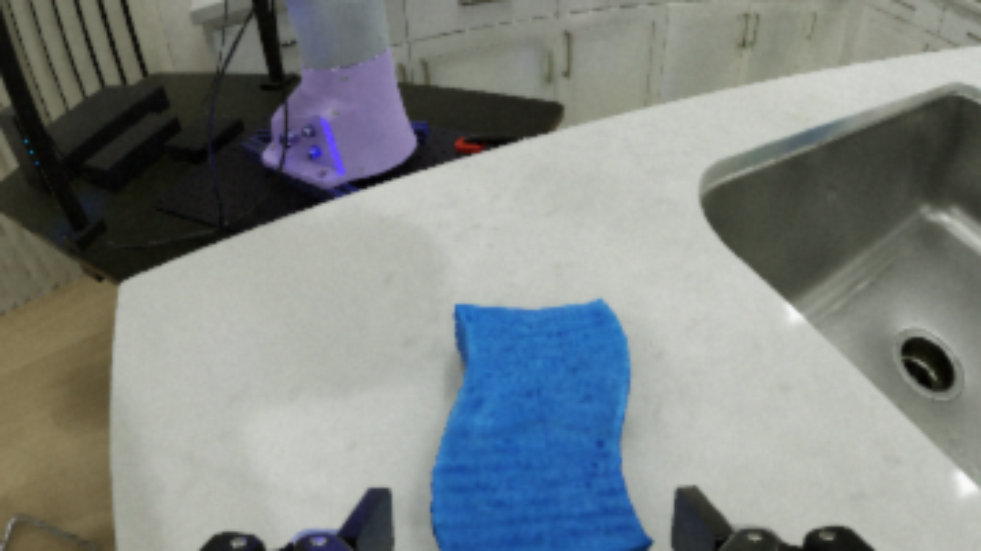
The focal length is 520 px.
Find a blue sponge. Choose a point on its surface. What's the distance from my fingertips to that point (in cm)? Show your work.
Where the fingertips would meet: at (531, 503), depth ≈ 15.9 cm
Blue sponge: at (557, 439), depth ≈ 17.6 cm
Forward = object depth − fingertip depth = 17.6 − 15.9 = 1.7 cm
Right of the fingertips ≈ 0.9 cm
Down from the fingertips ≈ -1.7 cm
Straight-line distance = √(forward² + right² + down²) = √(1.7² + 0.9² + (-1.7)²) = 2.6 cm
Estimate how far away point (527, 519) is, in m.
0.154
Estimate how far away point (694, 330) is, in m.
0.245
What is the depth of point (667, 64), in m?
1.821
